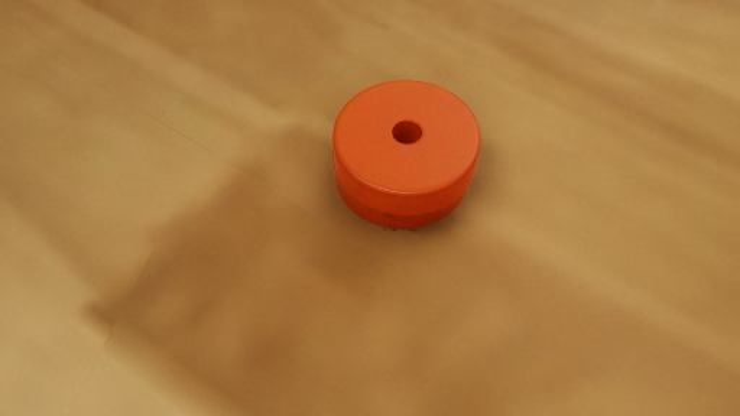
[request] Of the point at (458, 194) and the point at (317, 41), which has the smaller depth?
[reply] Of the point at (458, 194) and the point at (317, 41), nearest the camera position is the point at (458, 194).
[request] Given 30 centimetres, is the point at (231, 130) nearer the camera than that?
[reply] Yes.
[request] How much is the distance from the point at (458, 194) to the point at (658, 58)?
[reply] The point at (458, 194) and the point at (658, 58) are 8.7 centimetres apart.
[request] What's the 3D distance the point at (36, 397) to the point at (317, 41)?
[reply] Measured in 3D, the distance from the point at (36, 397) to the point at (317, 41) is 12.7 centimetres.
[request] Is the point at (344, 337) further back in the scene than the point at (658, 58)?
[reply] No.
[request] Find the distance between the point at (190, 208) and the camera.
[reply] The distance from the camera to the point at (190, 208) is 20.2 centimetres.
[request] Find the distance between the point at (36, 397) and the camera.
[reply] The camera's distance to the point at (36, 397) comes out to 17.4 centimetres.
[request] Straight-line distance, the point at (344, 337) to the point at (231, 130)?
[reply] Straight-line distance, the point at (344, 337) to the point at (231, 130): 7.1 centimetres.
